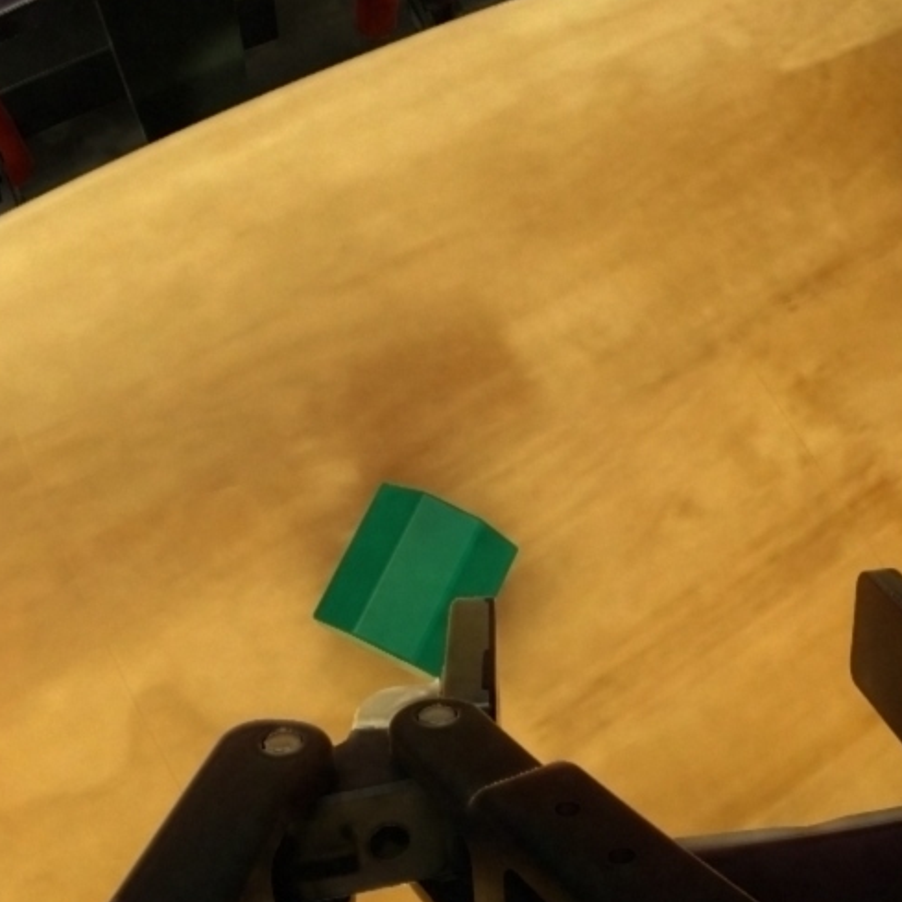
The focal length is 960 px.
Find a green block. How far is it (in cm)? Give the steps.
Location: (441, 539)
Opposite edges: (378, 656), (455, 506)
Apparent size = √((455 − 378)² + (656 − 506)²) = 169 px
Physical size ≈ 4.0 cm
Depth = focal length × physical size / apparent size = 960 × 4.0 / 169 = 22.7 cm
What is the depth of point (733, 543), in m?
0.265
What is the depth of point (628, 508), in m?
0.265
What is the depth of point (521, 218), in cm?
29.6
